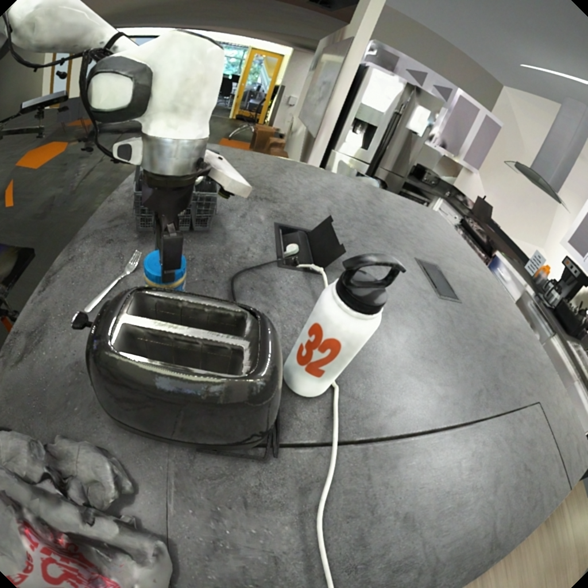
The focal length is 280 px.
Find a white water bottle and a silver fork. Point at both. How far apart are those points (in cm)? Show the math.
White water bottle: at (351, 329), depth ≈ 34.0 cm
Silver fork: at (130, 268), depth ≈ 54.1 cm
Gap across the image ≈ 44.6 cm
Depth gap = 54.1 − 34.0 = 20.1 cm
Straight-line distance = √(gap across the image² + depth gap²) = √(44.6² + 20.1²) = 48.9 cm
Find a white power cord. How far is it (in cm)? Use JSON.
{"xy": [328, 482], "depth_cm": 34.2}
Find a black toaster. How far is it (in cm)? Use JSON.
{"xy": [151, 351], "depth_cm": 30.6}
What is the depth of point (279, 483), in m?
0.35
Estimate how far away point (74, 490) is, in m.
0.20
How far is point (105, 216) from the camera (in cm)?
64.5
